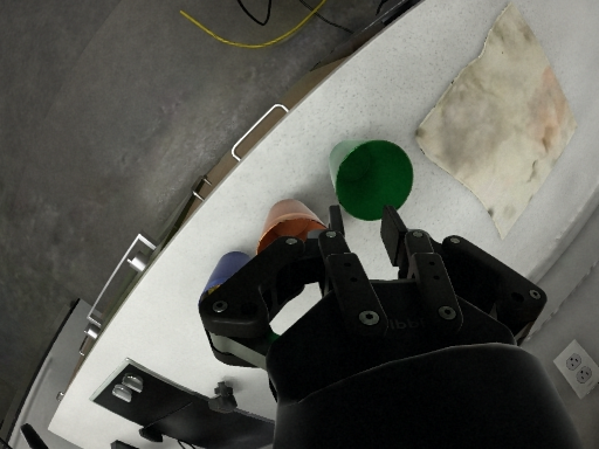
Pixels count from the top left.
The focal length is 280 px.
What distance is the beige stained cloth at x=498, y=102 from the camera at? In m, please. around 0.303 metres
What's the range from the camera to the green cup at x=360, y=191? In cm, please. around 31.0 centimetres
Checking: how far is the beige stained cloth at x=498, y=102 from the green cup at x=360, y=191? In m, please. around 0.254 metres
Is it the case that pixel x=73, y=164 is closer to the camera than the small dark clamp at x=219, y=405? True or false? false
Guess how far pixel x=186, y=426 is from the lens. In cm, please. around 56.0 centimetres
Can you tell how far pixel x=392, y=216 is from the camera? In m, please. around 0.150 metres
